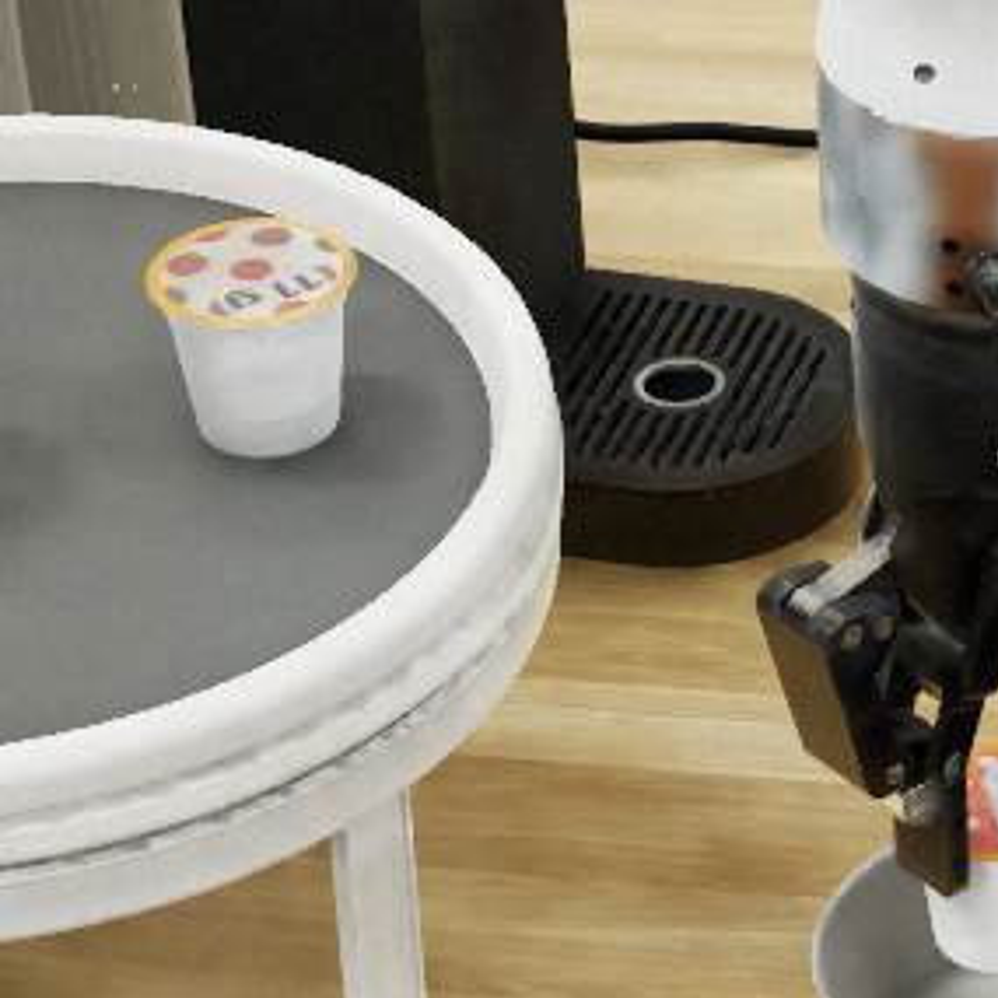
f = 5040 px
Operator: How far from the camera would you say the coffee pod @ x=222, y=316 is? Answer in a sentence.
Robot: The coffee pod @ x=222, y=316 is at a depth of 121 cm.
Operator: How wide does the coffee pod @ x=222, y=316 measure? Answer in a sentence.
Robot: The coffee pod @ x=222, y=316 measures 4 cm across.
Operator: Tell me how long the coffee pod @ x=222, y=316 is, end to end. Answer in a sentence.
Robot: Lengthwise, the coffee pod @ x=222, y=316 comes in at around 6 cm.
